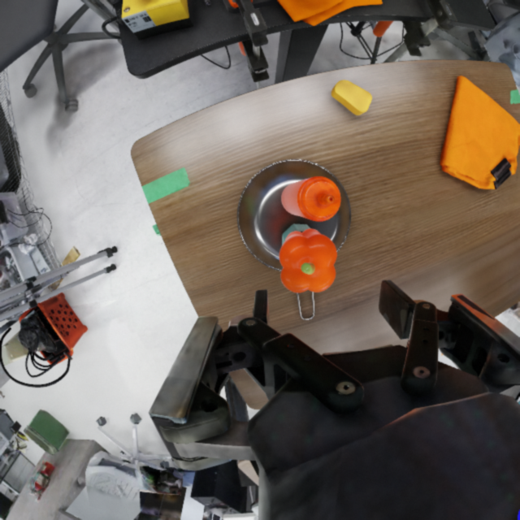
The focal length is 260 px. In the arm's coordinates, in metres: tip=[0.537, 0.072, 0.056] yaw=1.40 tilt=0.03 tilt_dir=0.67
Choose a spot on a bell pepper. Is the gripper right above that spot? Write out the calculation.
Bell pepper: at (308, 265)
Going straight down, the gripper lands at: (315, 276)
Error right in the image ~ -0.009 m
Error up in the image ~ 0.016 m
Image right, in the arm's axes = (cos(yaw), sin(yaw)) = (cos(1.40), sin(1.40)) = (0.170, 0.985)
Image up, in the arm's axes = (-sin(yaw), cos(yaw)) = (-0.985, 0.170)
Move = error right * image right + error up * image up = -0.009 * (0.170, 0.985) + 0.016 * (-0.985, 0.170) = (-0.017, -0.006) m
Goal = tip + move = (0.537, 0.072) + (-0.017, -0.006) = (0.520, 0.066) m
Distance to move = sqrt((-0.017)**2 + (-0.006)**2) = 0.018 m
Lined up (within 0.02 m)? 0.018 < 0.02, so yes
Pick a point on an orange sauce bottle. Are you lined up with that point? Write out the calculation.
Orange sauce bottle: at (298, 194)
Going straight down, the gripper lands at: (315, 276)
Error right in the image ~ -0.011 m
Error up in the image ~ 0.061 m
Image right, in the arm's axes = (cos(yaw), sin(yaw)) = (cos(1.40), sin(1.40)) = (0.170, 0.985)
Image up, in the arm's axes = (-sin(yaw), cos(yaw)) = (-0.985, 0.170)
Move = error right * image right + error up * image up = -0.011 * (0.170, 0.985) + 0.061 * (-0.985, 0.170) = (-0.062, 0.000) m
Goal = tip + move = (0.537, 0.072) + (-0.062, 0.000) = (0.475, 0.072) m
Distance to move = sqrt((-0.062)**2 + 0.000**2) = 0.062 m
Lined up (within 0.02 m)? 0.062 >= 0.02, so no
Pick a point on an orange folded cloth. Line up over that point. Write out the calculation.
Orange folded cloth: at (476, 140)
Going straight down, the gripper lands at: (315, 276)
Error right in the image ~ 0.263 m
Error up in the image ~ 0.134 m
Image right, in the arm's axes = (cos(yaw), sin(yaw)) = (cos(1.40), sin(1.40)) = (0.170, 0.985)
Image up, in the arm's axes = (-sin(yaw), cos(yaw)) = (-0.985, 0.170)
Move = error right * image right + error up * image up = 0.263 * (0.170, 0.985) + 0.134 * (-0.985, 0.170) = (-0.087, 0.282) m
Goal = tip + move = (0.537, 0.072) + (-0.087, 0.282) = (0.450, 0.354) m
Distance to move = sqrt((-0.087)**2 + 0.282**2) = 0.295 m
Already lined up (within 0.02 m)? 0.295 >= 0.02, so no
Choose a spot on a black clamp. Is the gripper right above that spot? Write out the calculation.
Black clamp: at (421, 32)
Going straight down, the gripper lands at: (315, 276)
Error right in the image ~ 0.221 m
Error up in the image ~ 0.311 m
Image right, in the arm's axes = (cos(yaw), sin(yaw)) = (cos(1.40), sin(1.40)) = (0.170, 0.985)
Image up, in the arm's axes = (-sin(yaw), cos(yaw)) = (-0.985, 0.170)
Move = error right * image right + error up * image up = 0.221 * (0.170, 0.985) + 0.311 * (-0.985, 0.170) = (-0.269, 0.271) m
Goal = tip + move = (0.537, 0.072) + (-0.269, 0.271) = (0.268, 0.343) m
Distance to move = sqrt((-0.269)**2 + 0.271**2) = 0.382 m
Lined up (within 0.02 m)? 0.382 >= 0.02, so no
